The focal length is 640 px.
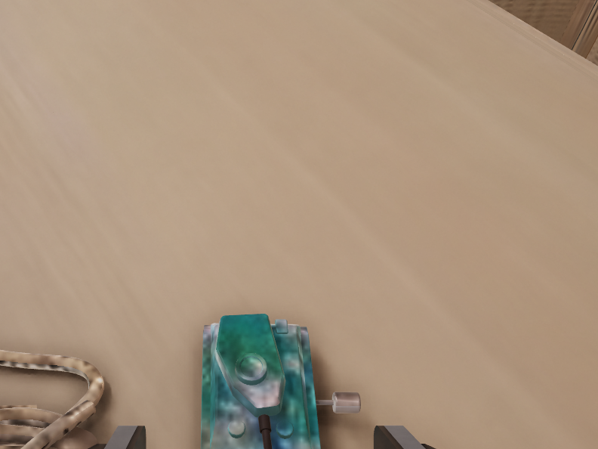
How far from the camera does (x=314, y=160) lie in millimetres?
288

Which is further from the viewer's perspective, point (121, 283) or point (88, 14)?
point (88, 14)

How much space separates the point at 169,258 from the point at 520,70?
213 mm

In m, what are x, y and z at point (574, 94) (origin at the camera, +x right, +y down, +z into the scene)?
(0.135, -0.064, 0.334)

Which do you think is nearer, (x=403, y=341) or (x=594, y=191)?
(x=403, y=341)

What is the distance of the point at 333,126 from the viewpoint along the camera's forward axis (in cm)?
30.4

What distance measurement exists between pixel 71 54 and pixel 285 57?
4.44 inches

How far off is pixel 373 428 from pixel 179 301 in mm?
81

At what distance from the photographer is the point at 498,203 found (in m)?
0.279

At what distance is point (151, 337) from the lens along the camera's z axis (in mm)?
221

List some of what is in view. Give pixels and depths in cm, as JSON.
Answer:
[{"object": "small green toy tank", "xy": [275, 429], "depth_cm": 18.4}]

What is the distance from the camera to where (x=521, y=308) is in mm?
245

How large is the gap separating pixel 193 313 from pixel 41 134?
12.3cm

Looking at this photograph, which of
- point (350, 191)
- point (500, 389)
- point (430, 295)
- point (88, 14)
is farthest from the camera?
point (88, 14)

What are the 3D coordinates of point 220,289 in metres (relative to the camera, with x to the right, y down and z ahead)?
(-0.030, 0.024, 0.238)

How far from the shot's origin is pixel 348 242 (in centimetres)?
25.8

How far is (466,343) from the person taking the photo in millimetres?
232

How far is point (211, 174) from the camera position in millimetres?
277
